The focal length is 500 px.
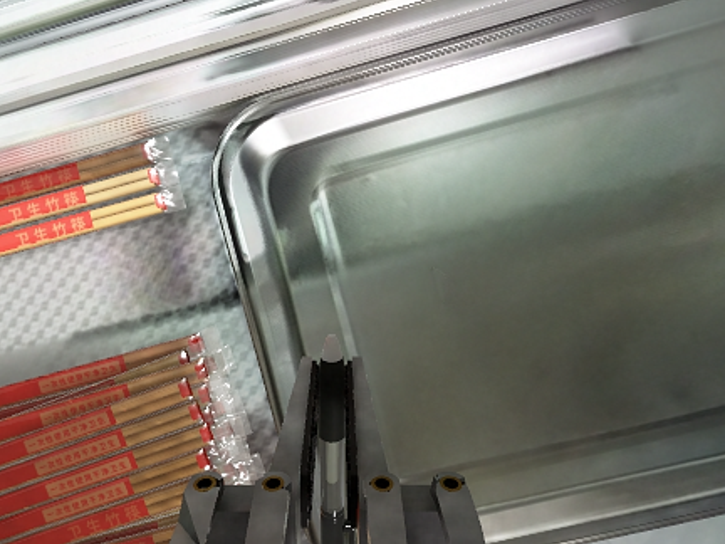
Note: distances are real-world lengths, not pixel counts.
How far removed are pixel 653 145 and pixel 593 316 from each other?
0.342 feet

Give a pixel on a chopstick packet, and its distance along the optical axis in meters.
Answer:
(46,388), 0.299 meters

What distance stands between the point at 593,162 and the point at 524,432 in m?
0.165

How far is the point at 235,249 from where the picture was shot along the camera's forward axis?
0.290m

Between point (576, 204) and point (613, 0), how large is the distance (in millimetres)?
110

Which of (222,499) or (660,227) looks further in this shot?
(660,227)

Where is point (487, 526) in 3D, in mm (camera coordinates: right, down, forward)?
(75, 153, 300)

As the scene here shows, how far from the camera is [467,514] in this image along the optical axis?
123 mm

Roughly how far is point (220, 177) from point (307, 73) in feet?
0.252

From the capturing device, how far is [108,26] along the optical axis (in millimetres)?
239

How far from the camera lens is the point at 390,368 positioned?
0.303 metres

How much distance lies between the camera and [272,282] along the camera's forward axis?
0.971ft

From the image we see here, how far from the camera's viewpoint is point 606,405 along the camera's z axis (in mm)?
302

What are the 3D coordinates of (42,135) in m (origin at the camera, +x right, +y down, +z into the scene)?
(-0.173, -0.074, 0.261)

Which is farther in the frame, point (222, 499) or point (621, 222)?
point (621, 222)

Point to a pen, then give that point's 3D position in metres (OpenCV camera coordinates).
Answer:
(328, 531), at (-0.016, 0.120, 0.227)

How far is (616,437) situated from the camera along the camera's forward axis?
303mm

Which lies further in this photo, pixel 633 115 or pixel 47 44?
pixel 633 115

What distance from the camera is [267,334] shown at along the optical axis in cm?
29.2
